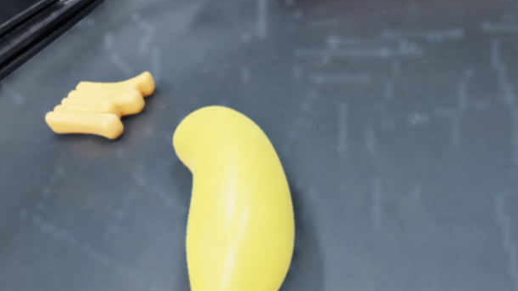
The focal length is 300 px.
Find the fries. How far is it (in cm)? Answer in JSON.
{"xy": [89, 117], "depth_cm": 17.4}
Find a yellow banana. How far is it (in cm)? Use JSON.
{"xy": [251, 236], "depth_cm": 6.9}
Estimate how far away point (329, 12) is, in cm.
19.9
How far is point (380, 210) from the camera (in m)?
0.094
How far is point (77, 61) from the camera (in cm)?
29.9
